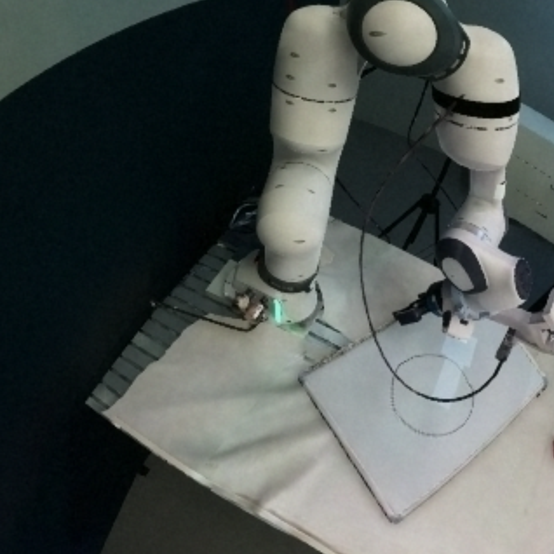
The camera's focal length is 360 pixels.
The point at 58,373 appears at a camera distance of 646 millimetres.
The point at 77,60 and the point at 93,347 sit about 591 millimetres from each other.
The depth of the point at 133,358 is 799 millimetres.
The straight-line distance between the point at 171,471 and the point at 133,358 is 778 millimetres.
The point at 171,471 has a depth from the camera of 1288 millimetres.
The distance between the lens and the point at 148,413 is 718 millimetres.
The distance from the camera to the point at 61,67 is 401 millimetres.
